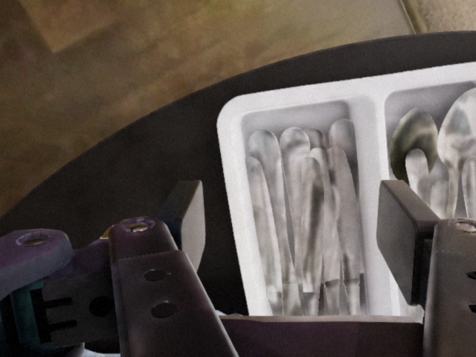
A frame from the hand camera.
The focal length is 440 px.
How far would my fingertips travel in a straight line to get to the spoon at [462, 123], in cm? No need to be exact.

~22 centimeters

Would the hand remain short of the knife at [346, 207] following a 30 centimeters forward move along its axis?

no

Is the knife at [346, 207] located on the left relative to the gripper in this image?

no

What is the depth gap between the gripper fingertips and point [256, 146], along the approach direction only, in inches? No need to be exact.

~6 inches

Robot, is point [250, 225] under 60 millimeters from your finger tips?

no

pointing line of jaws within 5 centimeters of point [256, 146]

yes

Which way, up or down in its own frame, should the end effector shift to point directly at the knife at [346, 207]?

down

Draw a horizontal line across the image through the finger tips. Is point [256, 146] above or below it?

above

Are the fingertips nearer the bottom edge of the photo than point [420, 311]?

no

